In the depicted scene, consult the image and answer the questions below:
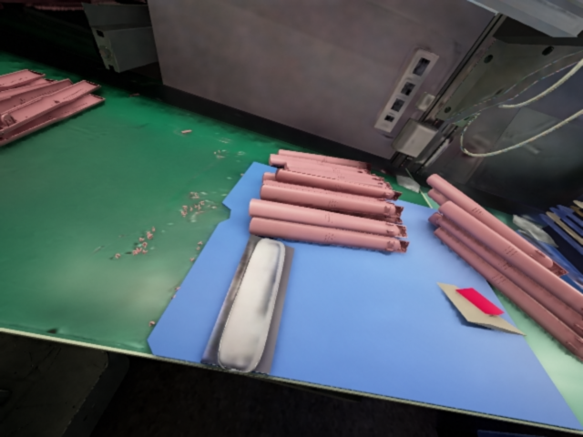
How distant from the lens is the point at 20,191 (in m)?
0.235

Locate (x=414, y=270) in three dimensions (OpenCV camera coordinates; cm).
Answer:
(21.9, 9.3, 32.1)

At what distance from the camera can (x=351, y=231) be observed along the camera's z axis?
30.8 cm

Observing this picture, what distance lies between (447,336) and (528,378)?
113 millimetres

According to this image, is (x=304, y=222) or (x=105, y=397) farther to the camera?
(x=105, y=397)

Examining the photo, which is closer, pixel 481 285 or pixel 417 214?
pixel 481 285

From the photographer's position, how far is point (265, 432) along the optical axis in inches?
29.54

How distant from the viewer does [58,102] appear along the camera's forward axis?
354 mm

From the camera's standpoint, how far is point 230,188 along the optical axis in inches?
13.46

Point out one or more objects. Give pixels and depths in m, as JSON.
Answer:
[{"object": "blue mat", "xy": [334, 296], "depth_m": 0.248}, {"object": "whitish elongated block", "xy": [247, 318], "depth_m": 0.191}, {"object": "long pink tube", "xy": [315, 219], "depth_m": 0.288}]

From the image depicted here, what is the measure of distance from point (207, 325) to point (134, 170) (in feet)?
0.956

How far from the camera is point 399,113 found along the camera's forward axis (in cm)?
54.0

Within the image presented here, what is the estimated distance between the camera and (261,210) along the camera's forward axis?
269mm

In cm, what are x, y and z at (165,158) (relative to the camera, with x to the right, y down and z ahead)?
(-24.5, -11.6, 35.0)

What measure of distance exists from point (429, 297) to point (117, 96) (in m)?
0.809

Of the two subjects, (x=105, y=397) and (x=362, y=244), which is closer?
(x=362, y=244)

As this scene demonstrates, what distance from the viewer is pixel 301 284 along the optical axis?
247 millimetres

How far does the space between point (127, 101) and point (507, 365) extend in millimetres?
891
